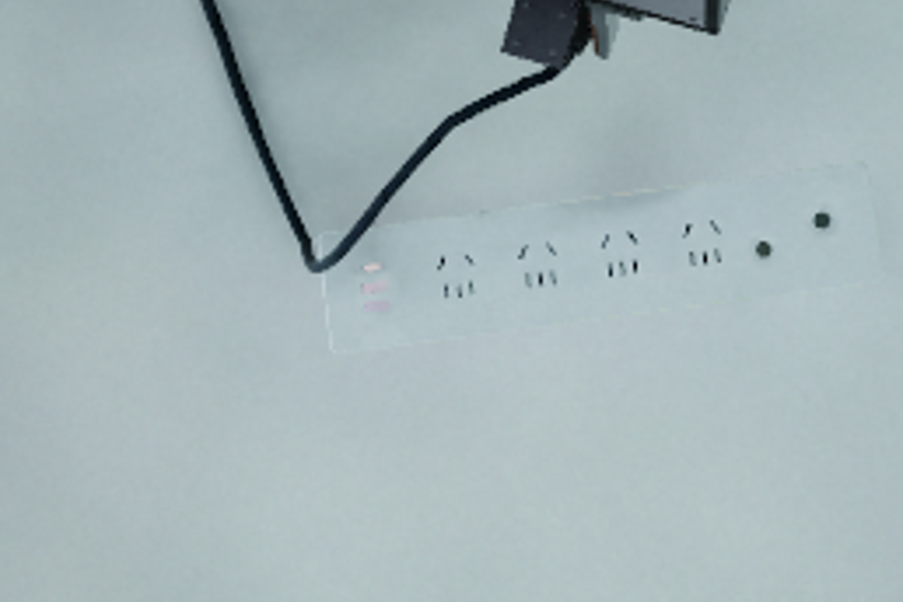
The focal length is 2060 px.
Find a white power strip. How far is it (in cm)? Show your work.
Position in the image: (715, 218)
Edge pixels: (326, 294), (874, 221)
Apparent size = √((874 - 326)² + (294 - 221)²) = 553 px
True size ≈ 27.7 cm
Depth = focal length · true size / apparent size = 2060 · 27.7 / 553 = 103.2 cm
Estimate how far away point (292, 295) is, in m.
1.035
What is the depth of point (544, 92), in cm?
104.2
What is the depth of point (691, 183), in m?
1.037
